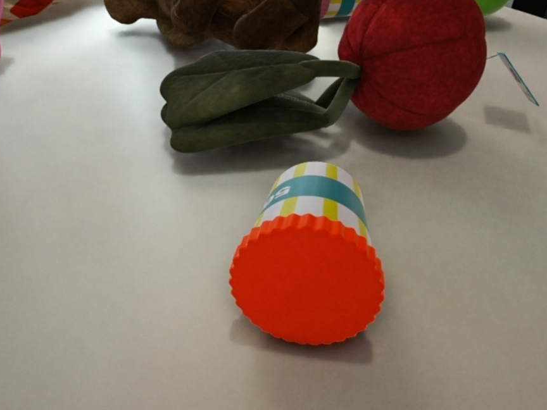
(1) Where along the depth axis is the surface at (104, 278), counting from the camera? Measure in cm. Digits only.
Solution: 15
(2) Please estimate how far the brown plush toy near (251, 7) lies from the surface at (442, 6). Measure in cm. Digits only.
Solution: 15
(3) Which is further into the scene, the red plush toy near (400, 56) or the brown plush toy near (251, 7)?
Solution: brown plush toy
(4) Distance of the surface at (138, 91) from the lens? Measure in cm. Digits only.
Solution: 29
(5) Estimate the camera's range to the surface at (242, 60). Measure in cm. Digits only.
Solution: 22
